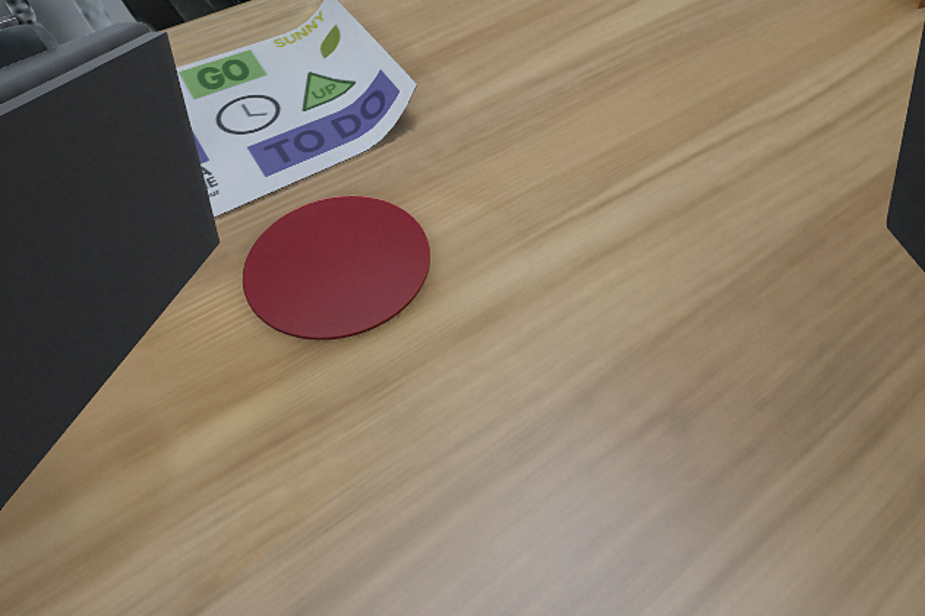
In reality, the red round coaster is 0.088 meters wide.
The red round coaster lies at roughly 0.366 meters from the camera.
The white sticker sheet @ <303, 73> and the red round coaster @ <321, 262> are 0.157 meters apart.
